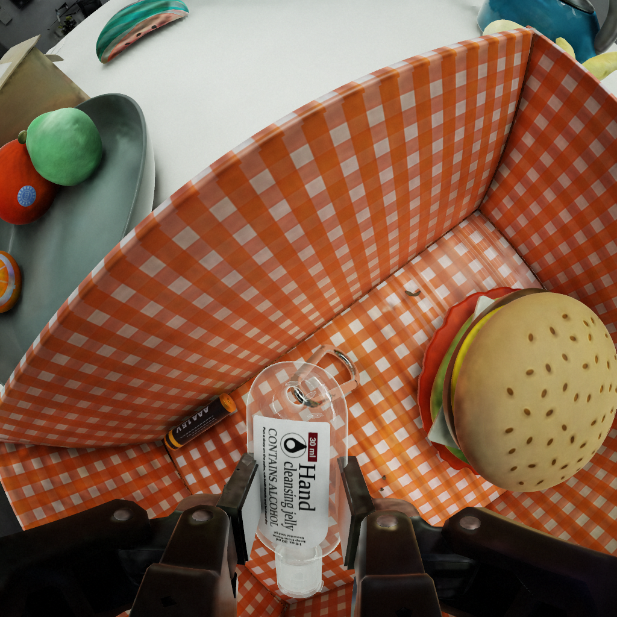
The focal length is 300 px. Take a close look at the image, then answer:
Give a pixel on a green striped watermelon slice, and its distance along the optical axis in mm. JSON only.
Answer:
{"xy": [147, 15], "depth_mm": 197}

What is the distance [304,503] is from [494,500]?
0.350 ft

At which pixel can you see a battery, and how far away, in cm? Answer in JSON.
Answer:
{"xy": [172, 442], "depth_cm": 13.4}

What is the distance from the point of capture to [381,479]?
0.12 m

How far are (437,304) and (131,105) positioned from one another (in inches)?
9.36

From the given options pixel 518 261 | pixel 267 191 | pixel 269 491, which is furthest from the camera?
pixel 518 261

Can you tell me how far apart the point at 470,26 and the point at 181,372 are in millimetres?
349

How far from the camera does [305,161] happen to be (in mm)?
64

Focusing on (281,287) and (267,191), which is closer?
(267,191)

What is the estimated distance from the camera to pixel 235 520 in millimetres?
62

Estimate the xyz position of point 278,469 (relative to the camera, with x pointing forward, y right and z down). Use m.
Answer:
(0.088, -0.010, 0.051)

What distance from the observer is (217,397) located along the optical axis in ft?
0.46

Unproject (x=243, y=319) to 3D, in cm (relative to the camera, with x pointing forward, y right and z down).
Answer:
(9.9, -2.2, 0.4)

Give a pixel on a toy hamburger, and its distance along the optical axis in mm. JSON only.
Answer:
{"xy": [484, 411], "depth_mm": 68}

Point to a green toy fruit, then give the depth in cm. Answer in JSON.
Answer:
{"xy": [56, 146], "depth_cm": 13.7}

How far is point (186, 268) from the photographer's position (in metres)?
0.07

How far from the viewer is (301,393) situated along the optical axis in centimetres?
9.3

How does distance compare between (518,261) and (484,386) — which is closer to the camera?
(484,386)

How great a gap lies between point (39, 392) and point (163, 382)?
47mm

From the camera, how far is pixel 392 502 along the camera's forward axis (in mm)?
69

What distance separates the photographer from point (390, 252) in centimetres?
11.8
